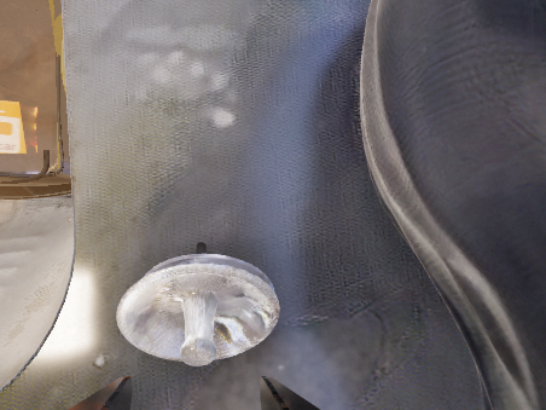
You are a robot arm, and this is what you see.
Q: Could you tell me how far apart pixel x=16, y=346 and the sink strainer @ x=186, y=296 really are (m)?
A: 0.153 meters.
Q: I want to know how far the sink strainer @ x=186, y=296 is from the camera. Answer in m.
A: 0.128 meters.
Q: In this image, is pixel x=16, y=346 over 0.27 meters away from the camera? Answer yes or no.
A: No.
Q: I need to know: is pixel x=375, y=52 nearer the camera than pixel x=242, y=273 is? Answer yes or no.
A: No.
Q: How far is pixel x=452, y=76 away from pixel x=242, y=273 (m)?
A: 0.089 meters.
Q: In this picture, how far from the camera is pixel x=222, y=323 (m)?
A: 0.144 meters.
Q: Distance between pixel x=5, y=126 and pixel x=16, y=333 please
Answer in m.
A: 0.161 meters.
